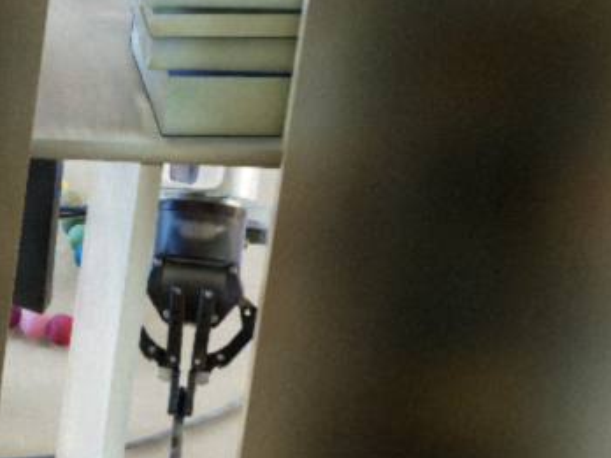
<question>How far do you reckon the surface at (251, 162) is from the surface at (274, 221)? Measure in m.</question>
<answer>0.05 meters</answer>
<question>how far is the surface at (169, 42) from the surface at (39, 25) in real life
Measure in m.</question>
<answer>0.11 meters</answer>
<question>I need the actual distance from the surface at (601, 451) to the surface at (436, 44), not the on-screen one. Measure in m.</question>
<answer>0.41 meters</answer>
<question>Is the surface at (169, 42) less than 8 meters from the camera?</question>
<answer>yes</answer>
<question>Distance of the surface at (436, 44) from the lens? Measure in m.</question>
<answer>3.96 meters</answer>
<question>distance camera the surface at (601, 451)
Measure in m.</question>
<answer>4.18 meters</answer>
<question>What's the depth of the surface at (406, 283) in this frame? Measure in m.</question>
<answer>4.07 meters</answer>
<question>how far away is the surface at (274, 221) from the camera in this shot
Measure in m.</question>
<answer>4.03 meters</answer>
